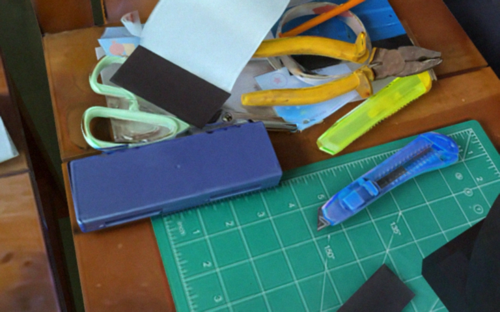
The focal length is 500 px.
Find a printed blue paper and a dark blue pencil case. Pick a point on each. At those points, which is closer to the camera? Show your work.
Printed blue paper: pixel (109, 39), depth ≈ 42.3 cm
Dark blue pencil case: pixel (246, 155), depth ≈ 38.0 cm
Compare the depths: 38.0 < 42.3
Answer: dark blue pencil case
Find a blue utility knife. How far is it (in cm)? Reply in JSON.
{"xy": [413, 158], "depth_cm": 41.7}
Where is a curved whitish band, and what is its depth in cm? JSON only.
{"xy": [299, 72], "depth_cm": 43.3}
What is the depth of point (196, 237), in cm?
36.6
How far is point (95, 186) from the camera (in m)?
0.353
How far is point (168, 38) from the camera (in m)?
0.415
